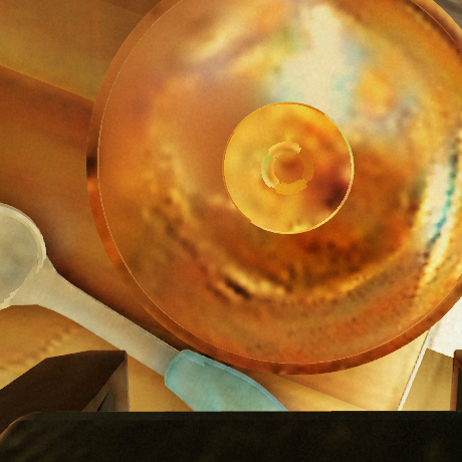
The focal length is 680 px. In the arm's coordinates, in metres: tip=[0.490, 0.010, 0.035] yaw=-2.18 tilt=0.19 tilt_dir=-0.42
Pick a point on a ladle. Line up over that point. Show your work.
Ladle: pixel (0, 257)
Where the gripper would land: (296, 357)
Error right in the picture ≈ -0.096 m
Error up in the picture ≈ 0.009 m
Picture right, in the arm's axes = (cos(yaw), sin(yaw)) = (cos(-2.18), sin(-2.18)) = (-0.572, -0.820)
Picture up, in the arm's axes = (-sin(yaw), cos(yaw)) = (0.820, -0.572)
Move = error right × picture right + error up × picture up = -0.096 × (-0.572, -0.820) + 0.009 × (0.820, -0.572) = (0.062, 0.074) m
Goal = tip + move = (0.490, 0.010) + (0.062, 0.074) = (0.552, 0.084) m
Distance to move = √(0.062² + 0.074²) = 0.097 m
Lined up to begin with (within 0.02 m)? 0.097 ≥ 0.02, so no
